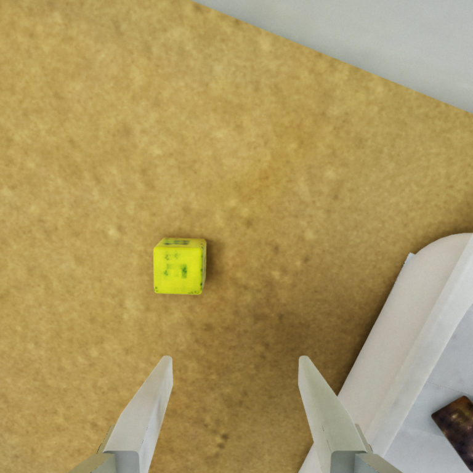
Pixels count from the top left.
The TCP must translate sideways to align with the yellow die at 186,273, by 4 cm to the left.
In the end effector frame, the vertical misalignment between the approach axis and the yellow die at 186,273 is 3 cm up.
The Euclidean distance from the gripper fingertips to pixel 388,5 is 20 cm.
I can touch pixel 241,7 with my fingertips by moving 0 cm to the right, 21 cm up and 9 cm forward.
Measured along the approach axis, the fingertips are short of the yellow die at 186,273 by 8 cm.
The gripper's remaining advance to be level with pixel 250,397 is 12 cm.
From the hand's current position, pixel 250,397 is to the right.
